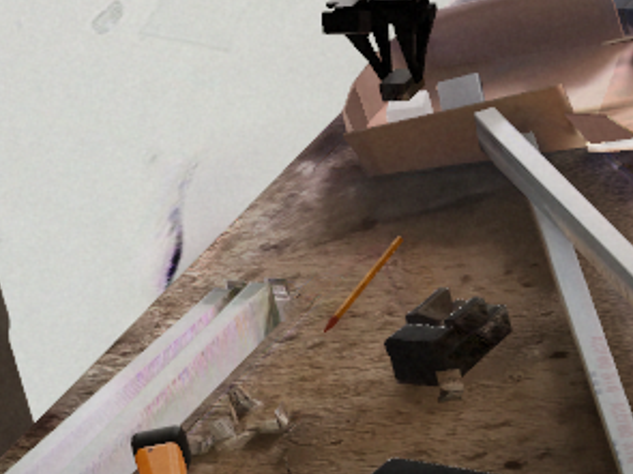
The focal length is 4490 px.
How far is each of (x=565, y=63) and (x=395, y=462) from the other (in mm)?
844

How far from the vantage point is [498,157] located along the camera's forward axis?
174.93 inches

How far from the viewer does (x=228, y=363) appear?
4.285m

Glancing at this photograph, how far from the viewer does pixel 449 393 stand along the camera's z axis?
4.140 metres

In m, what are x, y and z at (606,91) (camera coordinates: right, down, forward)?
(0.301, -0.152, 4.664)

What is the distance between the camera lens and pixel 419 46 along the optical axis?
14.975 ft

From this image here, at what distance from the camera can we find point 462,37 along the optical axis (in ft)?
15.764

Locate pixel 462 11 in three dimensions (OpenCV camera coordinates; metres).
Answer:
(0.156, -0.241, 4.791)

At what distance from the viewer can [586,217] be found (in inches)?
165.74

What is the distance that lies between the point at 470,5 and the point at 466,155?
258 mm

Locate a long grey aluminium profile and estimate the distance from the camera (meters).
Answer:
(576,228), 4.227 meters

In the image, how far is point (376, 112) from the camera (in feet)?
15.593

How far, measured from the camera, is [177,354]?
428.5 cm

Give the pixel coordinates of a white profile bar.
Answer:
(224, 357)

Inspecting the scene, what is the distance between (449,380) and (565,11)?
744 millimetres
